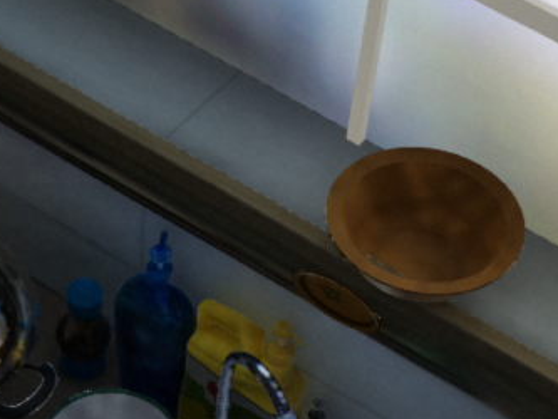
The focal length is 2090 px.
(1) What distance separates the surface at column 225, row 351 from the camera (feet)?
Solution: 9.0
(2) Need depth of the orange-brown bowl near column 458, row 206 from the camera. (in feet)
Solution: 8.6
(3) What depth would a depth sensor at the camera report for the surface at column 275, row 384 (feet)?
Solution: 8.4
